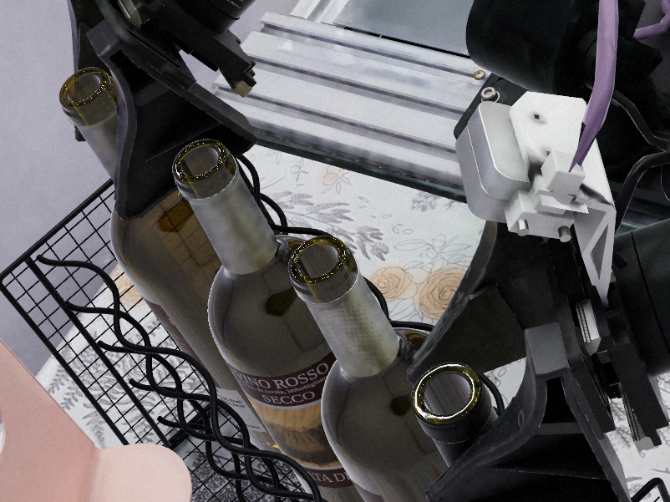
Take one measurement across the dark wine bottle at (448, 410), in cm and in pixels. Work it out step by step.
Physical size ≈ 3.0 cm
Edges: (422, 428), (485, 386)
Size in pixels = √((485 - 422)² + (428 - 386)²) = 76 px
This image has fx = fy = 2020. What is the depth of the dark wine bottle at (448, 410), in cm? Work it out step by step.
Distance from the camera = focal length × physical size / size in pixels = 2020 × 3.0 / 76 = 79.7 cm
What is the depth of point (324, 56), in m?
1.385
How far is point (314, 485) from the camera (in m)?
0.924
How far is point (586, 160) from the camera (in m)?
0.730
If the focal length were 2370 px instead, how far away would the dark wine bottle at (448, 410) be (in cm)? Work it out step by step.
Distance from the camera = focal length × physical size / size in pixels = 2370 × 3.0 / 76 = 93.6 cm
